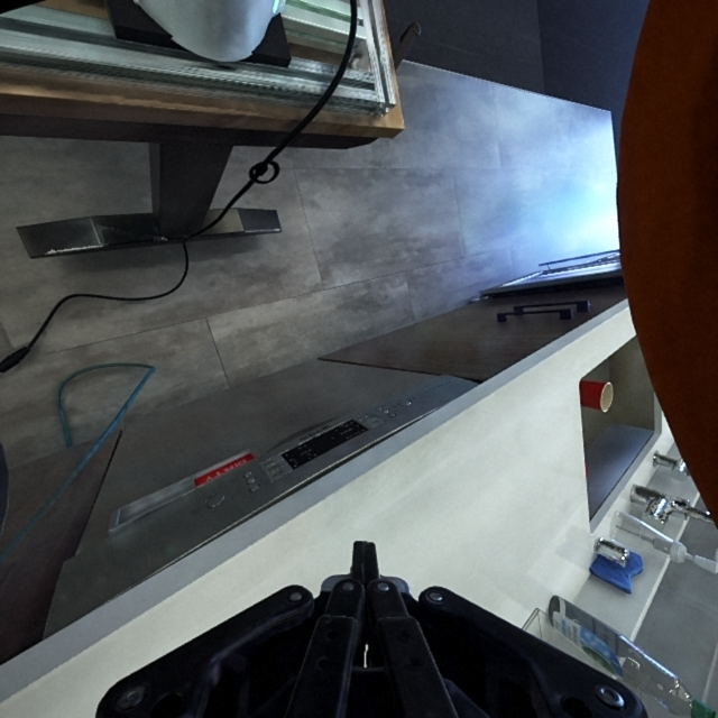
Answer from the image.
From the viewpoint of this shot, is the black power cord near (318, 104) under 90 cm away?
Yes

Please tell me the depth of the blue sponge near (618, 580) as seen from the camera. I need it in cm.
70.0 cm

How much distance separates the camera from the surface at (52, 141)? I need it in cm.
79.8 cm

If you stretched a string from the flat dark panel near (552, 281) straight to the black power cord near (318, 104), how long would it be? I need it in cm.
133.8 cm

nearer the camera? the dishwasher door near (321, 401) or the flat dark panel near (552, 281)
The dishwasher door

From where this photo was taken, how far away is the surface at (199, 272)? I need it in cm.
100.1 cm

If I drew a straight line from the dishwasher door near (321, 401) to the blue sponge near (618, 580), how long would it be? I need it in cm.
79.7 cm

What depth would a depth sensor at the camera report for the surface at (275, 672)? I need it in cm.
10.2 cm

